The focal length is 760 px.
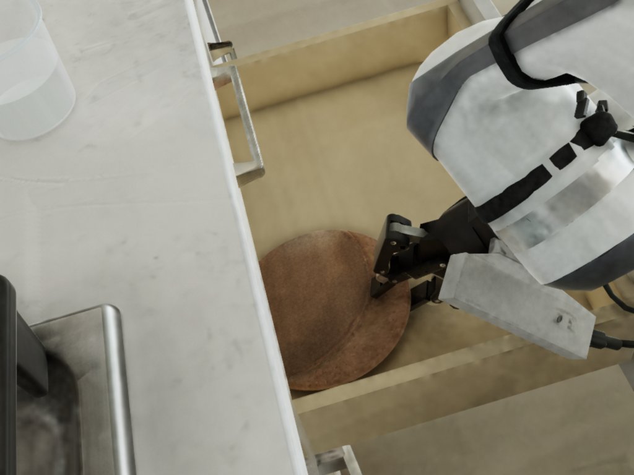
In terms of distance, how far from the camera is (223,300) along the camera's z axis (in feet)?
1.23

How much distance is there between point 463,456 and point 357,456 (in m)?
0.18

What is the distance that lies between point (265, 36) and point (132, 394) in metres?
1.76

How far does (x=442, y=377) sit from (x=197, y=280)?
0.32 meters

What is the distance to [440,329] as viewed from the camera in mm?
740

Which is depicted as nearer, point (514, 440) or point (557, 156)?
point (557, 156)

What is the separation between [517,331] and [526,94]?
0.21 metres

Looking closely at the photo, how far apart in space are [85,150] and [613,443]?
1.06 metres

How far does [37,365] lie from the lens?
348 millimetres

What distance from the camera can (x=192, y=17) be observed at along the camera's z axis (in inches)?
20.55

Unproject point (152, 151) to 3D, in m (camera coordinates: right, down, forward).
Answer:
(-0.096, -0.051, 0.447)

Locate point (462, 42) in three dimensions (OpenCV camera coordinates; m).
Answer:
(0.084, -0.112, 0.440)

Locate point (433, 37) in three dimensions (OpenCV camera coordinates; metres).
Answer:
(0.144, -0.249, 0.948)

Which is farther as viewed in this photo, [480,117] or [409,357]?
[409,357]

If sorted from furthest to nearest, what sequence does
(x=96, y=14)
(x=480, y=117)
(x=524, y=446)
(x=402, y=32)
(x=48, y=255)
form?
(x=524, y=446) > (x=402, y=32) > (x=96, y=14) > (x=480, y=117) > (x=48, y=255)

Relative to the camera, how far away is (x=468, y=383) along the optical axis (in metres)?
0.66

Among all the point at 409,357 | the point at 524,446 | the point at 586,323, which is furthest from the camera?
the point at 524,446

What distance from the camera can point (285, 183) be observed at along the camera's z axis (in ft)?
2.91

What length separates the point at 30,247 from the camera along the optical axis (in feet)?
1.37

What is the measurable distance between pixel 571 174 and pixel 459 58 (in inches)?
3.65

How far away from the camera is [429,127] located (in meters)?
0.46

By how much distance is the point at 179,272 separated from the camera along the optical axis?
1.280 feet

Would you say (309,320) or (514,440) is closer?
(309,320)
